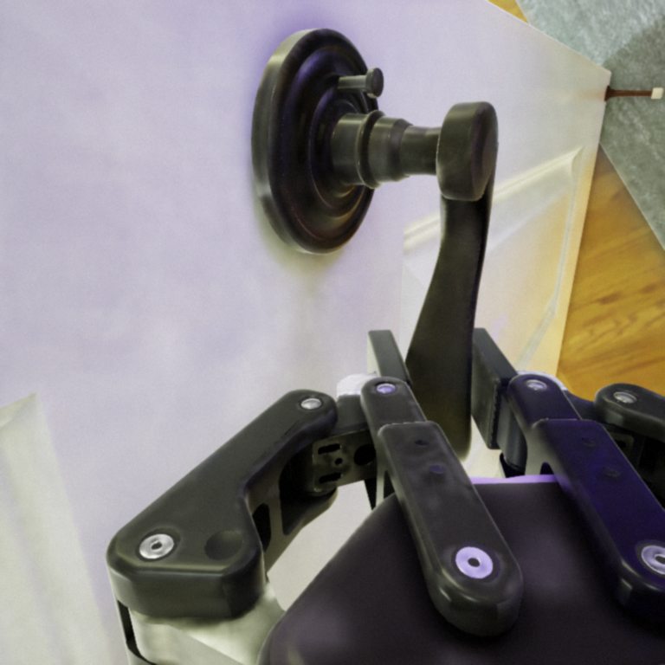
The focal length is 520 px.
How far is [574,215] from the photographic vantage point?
2.581 feet

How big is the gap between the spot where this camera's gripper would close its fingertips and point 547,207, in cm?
46.3

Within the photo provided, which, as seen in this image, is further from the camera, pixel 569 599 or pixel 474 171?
pixel 474 171

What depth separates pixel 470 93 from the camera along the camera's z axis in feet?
0.905

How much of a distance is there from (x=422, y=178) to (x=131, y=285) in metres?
0.167

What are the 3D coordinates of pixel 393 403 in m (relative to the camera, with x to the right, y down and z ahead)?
(0.014, 0.016, 0.116)

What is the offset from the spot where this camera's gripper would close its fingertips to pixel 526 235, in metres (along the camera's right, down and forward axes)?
(0.152, -0.099, 0.317)

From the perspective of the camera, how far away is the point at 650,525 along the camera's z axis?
0.075m

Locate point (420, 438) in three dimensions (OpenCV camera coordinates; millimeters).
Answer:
(16, 20, 96)

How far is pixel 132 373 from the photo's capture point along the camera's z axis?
11.8 centimetres

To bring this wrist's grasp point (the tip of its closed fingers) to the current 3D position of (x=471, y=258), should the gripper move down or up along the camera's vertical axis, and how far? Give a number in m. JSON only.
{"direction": "up", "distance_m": 0.029}

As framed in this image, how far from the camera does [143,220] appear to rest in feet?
0.368

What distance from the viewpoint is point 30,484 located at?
105 mm

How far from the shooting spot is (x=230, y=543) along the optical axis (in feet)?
0.259

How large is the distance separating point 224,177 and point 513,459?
101 millimetres

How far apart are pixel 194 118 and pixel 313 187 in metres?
0.041

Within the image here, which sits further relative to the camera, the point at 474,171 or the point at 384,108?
the point at 384,108

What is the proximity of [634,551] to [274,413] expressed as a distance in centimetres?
7.0

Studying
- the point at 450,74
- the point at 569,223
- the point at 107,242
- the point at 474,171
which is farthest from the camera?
the point at 569,223

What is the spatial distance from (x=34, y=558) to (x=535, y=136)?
454 millimetres

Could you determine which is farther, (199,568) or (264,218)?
(264,218)

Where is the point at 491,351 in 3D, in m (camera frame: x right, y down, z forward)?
(0.045, 0.006, 0.147)

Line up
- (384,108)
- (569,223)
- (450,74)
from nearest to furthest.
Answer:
(384,108) < (450,74) < (569,223)

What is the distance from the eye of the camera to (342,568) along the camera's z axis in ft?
0.254

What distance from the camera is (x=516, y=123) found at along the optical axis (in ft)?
1.222

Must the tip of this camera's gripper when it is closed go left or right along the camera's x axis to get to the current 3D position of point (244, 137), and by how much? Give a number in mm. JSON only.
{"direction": "left", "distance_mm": 53}
